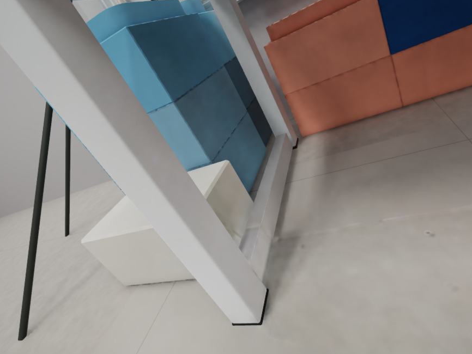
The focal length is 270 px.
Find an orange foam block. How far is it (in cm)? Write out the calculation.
Location: (369, 97)
Edges: (294, 119), (396, 80)
Size in the image = √((396 - 294)² + (119 - 80)²) = 109 px
Actual size ≈ 29.8 cm
Distance from the camera = focal length × actual size / size in the image = 270 × 29.8 / 109 = 73.8 cm
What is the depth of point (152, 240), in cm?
48.5
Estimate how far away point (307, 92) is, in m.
0.785
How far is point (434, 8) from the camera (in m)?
0.618
